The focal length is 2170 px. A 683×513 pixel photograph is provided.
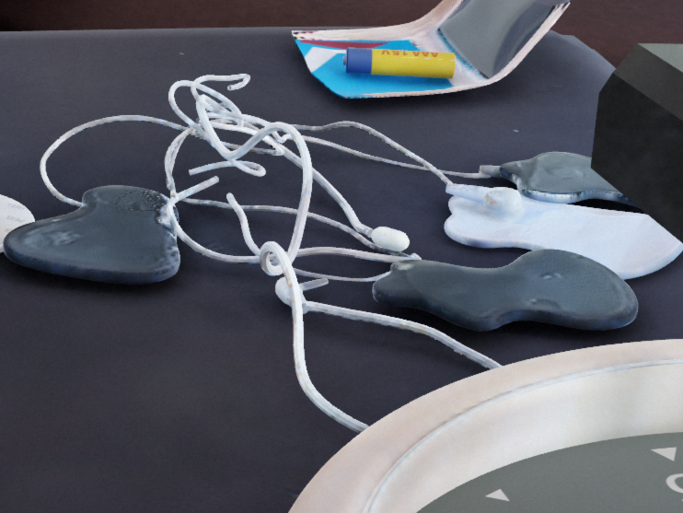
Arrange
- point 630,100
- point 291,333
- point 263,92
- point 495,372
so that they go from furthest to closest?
1. point 263,92
2. point 291,333
3. point 495,372
4. point 630,100

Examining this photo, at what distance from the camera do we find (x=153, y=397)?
603 mm

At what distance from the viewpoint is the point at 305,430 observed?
58.8cm

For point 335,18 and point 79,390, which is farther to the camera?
point 335,18

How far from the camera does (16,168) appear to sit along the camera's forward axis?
76.2 cm

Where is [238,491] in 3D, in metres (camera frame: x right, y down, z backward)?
(-0.026, 0.060, -0.555)

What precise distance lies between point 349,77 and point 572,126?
0.09 meters

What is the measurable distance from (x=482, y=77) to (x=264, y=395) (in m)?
0.29

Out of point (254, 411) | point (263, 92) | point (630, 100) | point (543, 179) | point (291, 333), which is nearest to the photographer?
point (630, 100)

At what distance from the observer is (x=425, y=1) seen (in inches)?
47.14

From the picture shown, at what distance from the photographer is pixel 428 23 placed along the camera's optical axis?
0.91 meters

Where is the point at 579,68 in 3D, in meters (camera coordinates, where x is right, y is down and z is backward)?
(0.098, -0.077, -0.894)

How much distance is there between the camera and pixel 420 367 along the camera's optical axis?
62.6 cm

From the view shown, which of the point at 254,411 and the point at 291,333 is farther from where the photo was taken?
the point at 291,333

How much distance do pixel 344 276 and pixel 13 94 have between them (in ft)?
0.69

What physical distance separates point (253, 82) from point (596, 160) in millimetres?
426

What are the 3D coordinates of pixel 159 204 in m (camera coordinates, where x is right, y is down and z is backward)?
(-0.060, -0.017, -0.714)

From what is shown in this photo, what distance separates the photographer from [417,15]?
1.18 m

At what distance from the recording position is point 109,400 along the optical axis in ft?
1.97

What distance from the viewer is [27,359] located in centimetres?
62.2

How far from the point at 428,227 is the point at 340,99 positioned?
132 mm

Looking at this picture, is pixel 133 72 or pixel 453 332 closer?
pixel 453 332

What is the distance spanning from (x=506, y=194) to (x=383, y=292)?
3.59 inches
